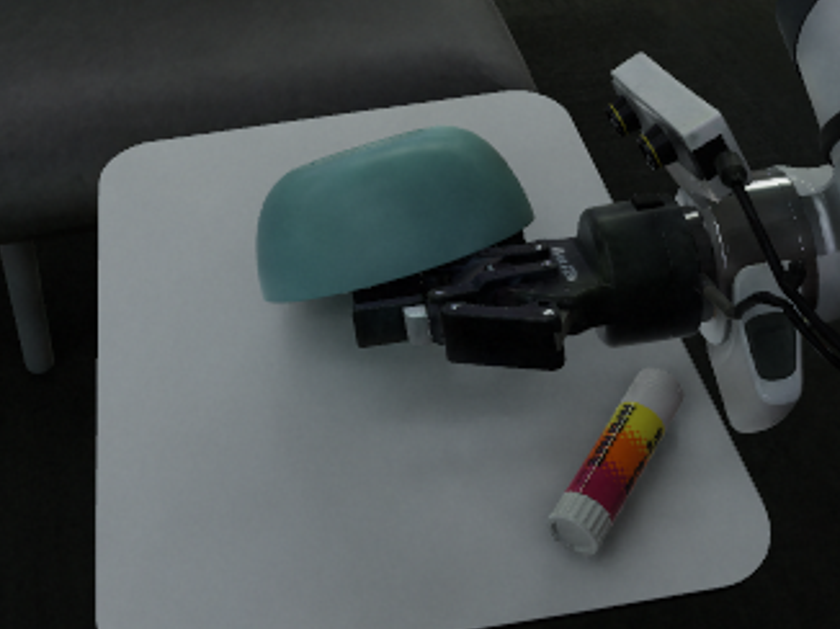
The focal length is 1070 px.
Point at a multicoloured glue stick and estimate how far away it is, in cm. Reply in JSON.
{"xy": [637, 439], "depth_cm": 58.3}
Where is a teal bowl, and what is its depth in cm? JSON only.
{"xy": [377, 192], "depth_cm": 56.7}
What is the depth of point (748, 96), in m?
1.868
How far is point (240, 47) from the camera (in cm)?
119.8
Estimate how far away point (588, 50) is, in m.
1.963
